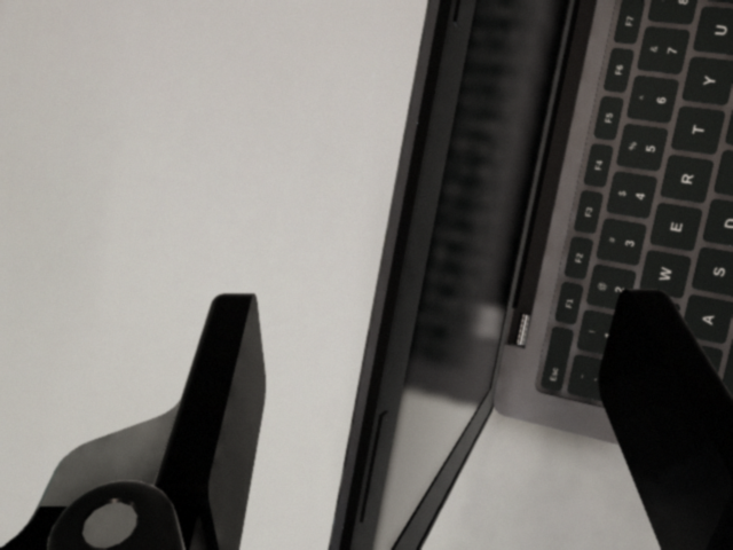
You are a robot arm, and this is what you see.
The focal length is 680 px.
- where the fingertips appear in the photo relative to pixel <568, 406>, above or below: Above.
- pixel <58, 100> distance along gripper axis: 25.2 centimeters.
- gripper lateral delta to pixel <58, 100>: Left by 17.0 centimeters.
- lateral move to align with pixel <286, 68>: Left by 4.8 centimeters.
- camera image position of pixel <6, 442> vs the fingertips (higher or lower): Lower.
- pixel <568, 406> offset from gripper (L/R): Right by 7.3 centimeters.
